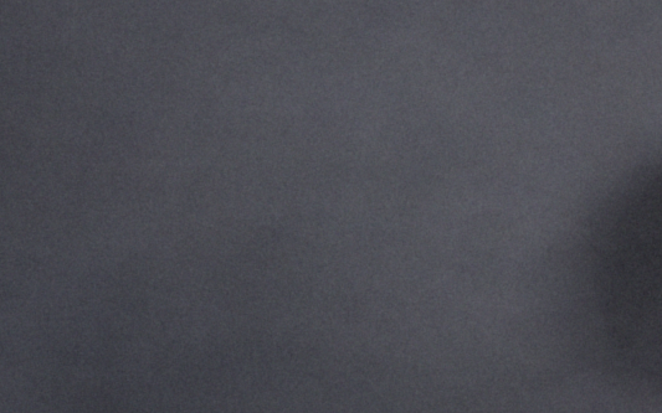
1. So how far away from us is the spot at column 658, row 215 in this picture? Roughly is fine.
0.10m
2. depth from camera for the spot at column 658, row 133
Roughly is fine.
0.10m
3. How far is it from the spot at column 643, row 48 over to the spot at column 256, row 226? Roughly is fine.
0.07m
4. The spot at column 313, row 390 — depth? Roughly is fine.
0.10m
5. Please report the distance between the lens and the spot at column 635, row 225. Roughly is fine.
0.10m
6. Give me the depth of the spot at column 39, row 195. Roughly is fine.
0.10m
7. Compute the depth of the spot at column 643, row 48 in camera coordinates. Roughly is fine.
0.10m
